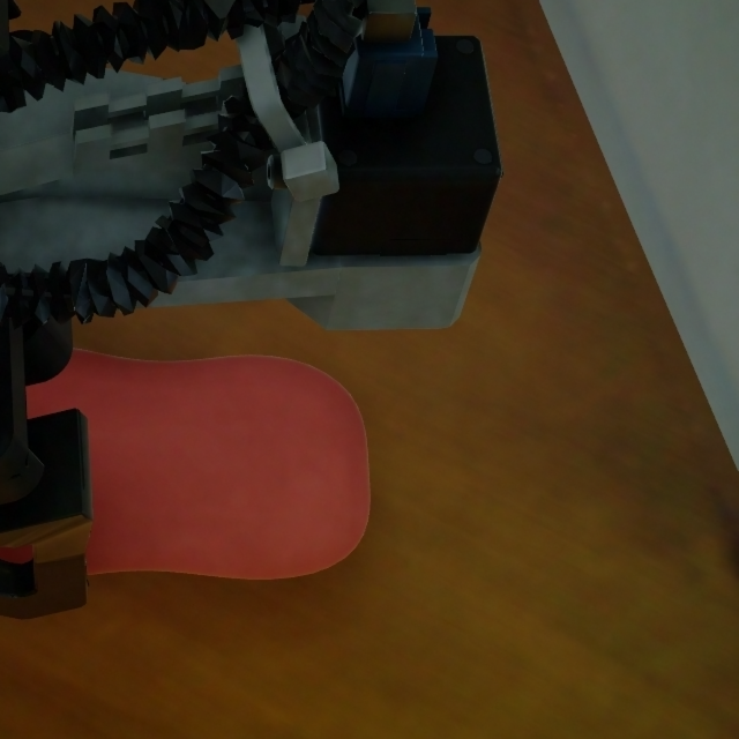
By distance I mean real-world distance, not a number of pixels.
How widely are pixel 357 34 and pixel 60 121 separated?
6.7 cm

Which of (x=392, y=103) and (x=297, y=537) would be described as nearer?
(x=392, y=103)

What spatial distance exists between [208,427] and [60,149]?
10.5 centimetres

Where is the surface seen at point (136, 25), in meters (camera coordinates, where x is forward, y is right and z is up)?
(0.376, -0.034, 0.051)

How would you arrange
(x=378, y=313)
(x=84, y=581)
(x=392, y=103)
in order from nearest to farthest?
(x=392, y=103) → (x=378, y=313) → (x=84, y=581)

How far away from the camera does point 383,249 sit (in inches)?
16.68

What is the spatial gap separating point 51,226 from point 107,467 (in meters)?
0.095

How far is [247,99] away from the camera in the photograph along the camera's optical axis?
39.4cm

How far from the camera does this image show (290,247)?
0.417 m

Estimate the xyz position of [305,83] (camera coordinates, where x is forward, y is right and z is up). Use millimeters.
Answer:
(386, -10, 43)

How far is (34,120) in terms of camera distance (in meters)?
0.426

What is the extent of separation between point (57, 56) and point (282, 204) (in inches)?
2.12

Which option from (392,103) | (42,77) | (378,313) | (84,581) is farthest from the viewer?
(84,581)

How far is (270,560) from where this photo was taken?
1.641ft

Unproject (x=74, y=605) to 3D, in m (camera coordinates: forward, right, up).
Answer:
(0.498, -0.058, -0.046)

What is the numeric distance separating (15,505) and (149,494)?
0.072 m

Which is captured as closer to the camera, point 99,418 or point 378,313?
point 378,313

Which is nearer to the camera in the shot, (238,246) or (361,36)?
(361,36)

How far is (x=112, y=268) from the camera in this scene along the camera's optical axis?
0.394 meters

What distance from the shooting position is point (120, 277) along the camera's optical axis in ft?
1.295

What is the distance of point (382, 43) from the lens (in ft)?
1.302

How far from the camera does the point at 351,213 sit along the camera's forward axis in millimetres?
413

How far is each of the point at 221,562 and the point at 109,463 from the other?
0.029 m
